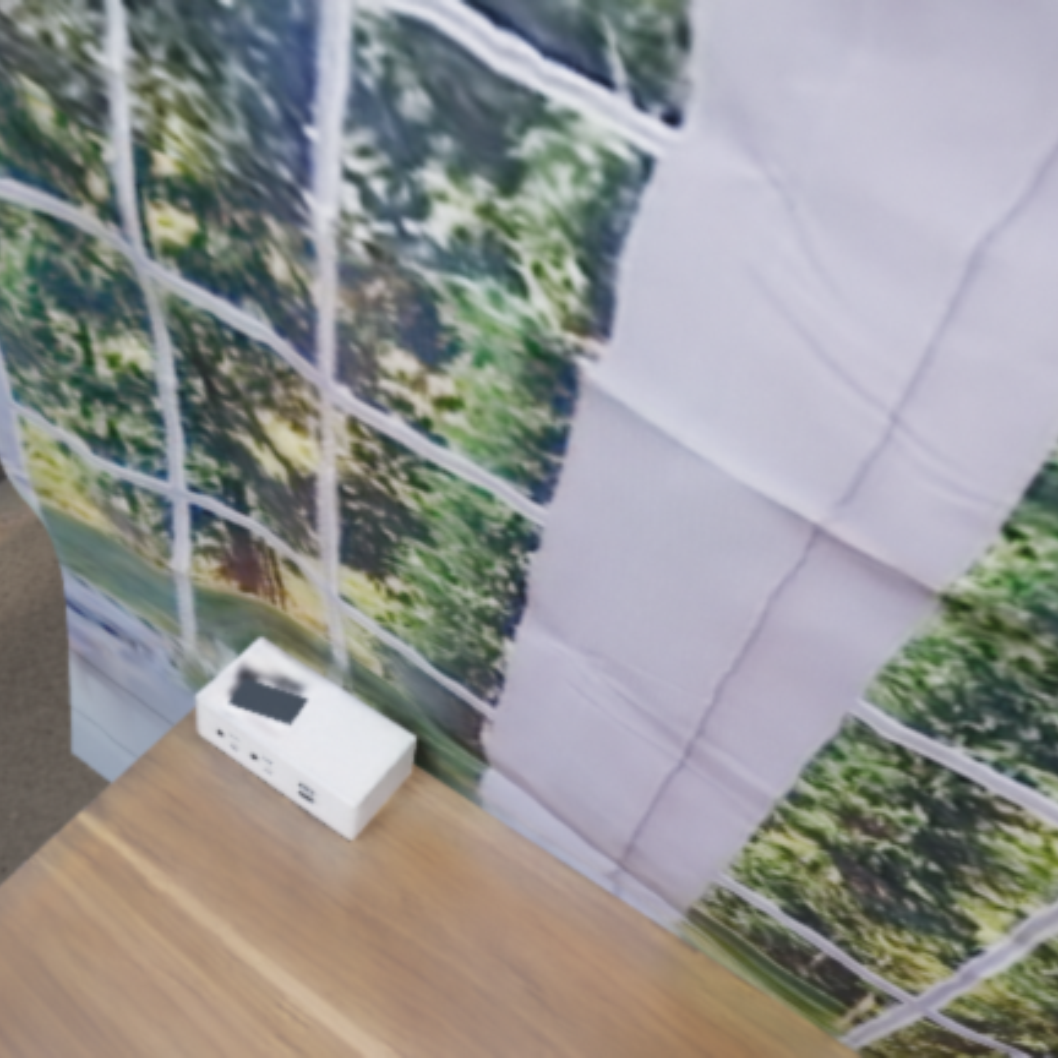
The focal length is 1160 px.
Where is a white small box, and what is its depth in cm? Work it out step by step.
Location: (324, 728)
Opposite edges: (218, 673), (390, 795)
Size in pixels = sqrt((390 - 218)^2 + (795 - 673)^2) = 211 px
Real size ≈ 14.5 cm
Depth = focal length * real size / size in pixels = 1160 * 14.5 / 211 = 79.7 cm
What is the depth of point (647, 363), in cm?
42.9
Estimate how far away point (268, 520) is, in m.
0.745
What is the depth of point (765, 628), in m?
0.484
